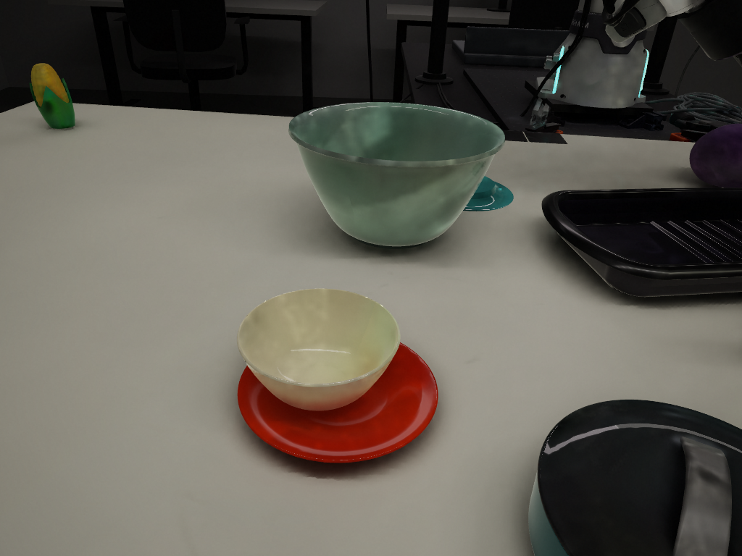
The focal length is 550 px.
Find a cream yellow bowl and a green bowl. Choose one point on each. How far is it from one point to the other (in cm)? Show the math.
Cream yellow bowl: pixel (290, 350), depth ≈ 30.3 cm
Green bowl: pixel (374, 187), depth ≈ 37.7 cm
Gap in the image plane ≈ 11.3 cm
Depth gap = 37.7 - 30.3 = 7.4 cm
Total distance = sqrt(gap in the image plane^2 + depth gap^2) = sqrt(11.3^2 + 7.4^2) = 13.5 cm
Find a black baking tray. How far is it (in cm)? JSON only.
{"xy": [640, 255], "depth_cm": 44.3}
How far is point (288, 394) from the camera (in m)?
0.249
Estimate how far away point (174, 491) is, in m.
0.237
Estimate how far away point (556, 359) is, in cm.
32.6
